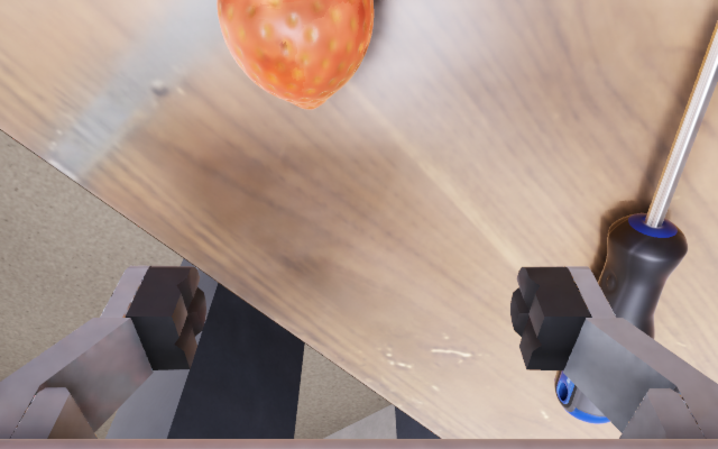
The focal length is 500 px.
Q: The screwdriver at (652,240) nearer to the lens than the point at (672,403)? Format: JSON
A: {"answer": false}
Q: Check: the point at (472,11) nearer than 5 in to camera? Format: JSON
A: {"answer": false}
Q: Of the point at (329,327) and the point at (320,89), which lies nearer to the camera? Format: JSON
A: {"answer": "point at (320,89)"}
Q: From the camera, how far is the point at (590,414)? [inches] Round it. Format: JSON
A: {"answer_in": 9}
